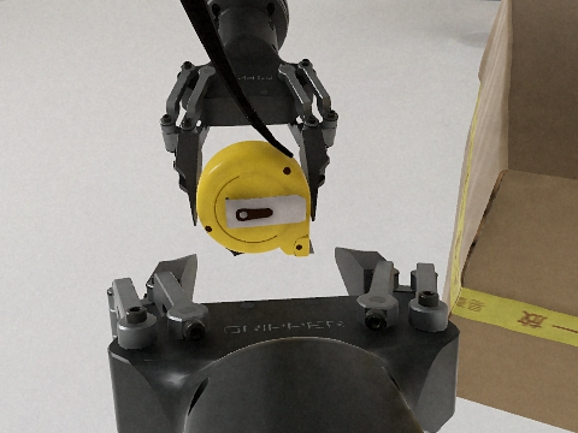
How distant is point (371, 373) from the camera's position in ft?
0.289

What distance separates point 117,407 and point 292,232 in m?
0.148

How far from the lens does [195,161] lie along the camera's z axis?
0.257 meters

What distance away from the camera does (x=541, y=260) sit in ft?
0.612

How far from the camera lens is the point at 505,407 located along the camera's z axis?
0.253 m

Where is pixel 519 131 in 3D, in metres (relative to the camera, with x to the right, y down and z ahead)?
(0.091, -0.034, 0.187)

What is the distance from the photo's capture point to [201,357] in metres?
0.111

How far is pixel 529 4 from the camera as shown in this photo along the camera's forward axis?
306 millimetres

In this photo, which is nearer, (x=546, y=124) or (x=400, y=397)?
(x=400, y=397)

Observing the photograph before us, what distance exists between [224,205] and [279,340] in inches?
5.96

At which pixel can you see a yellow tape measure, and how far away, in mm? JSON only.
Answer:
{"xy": [266, 185], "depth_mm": 235}

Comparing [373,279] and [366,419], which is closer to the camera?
[366,419]

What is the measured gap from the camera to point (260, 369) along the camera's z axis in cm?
8.4

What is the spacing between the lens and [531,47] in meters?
0.252

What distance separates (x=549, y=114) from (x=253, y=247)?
0.498 feet

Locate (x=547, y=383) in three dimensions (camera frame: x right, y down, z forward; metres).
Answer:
(0.125, 0.081, 0.230)

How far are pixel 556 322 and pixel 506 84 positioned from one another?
0.359 feet
